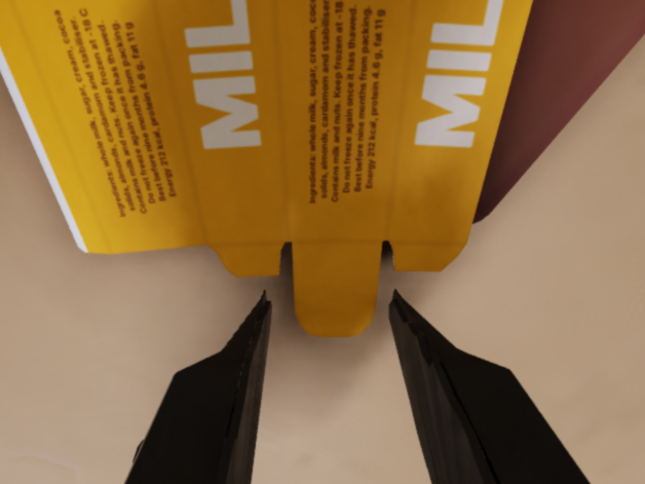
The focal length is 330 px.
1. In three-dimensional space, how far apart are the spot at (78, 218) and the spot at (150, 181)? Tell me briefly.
About 2.0 centimetres, straight-line.
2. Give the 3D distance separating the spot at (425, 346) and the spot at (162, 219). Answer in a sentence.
That's roughly 6.4 centimetres.
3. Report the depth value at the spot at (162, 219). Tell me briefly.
Approximately 7.6 centimetres.
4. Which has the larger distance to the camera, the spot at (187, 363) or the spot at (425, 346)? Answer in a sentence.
The spot at (187, 363), it's more distant.
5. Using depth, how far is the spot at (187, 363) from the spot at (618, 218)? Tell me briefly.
approx 14.9 centimetres
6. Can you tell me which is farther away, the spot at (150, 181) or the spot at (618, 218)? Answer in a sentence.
That would be the spot at (618, 218).
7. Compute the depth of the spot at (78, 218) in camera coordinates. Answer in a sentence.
Its depth is about 7.5 centimetres.
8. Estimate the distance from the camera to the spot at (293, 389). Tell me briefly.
Close to 12.4 centimetres.
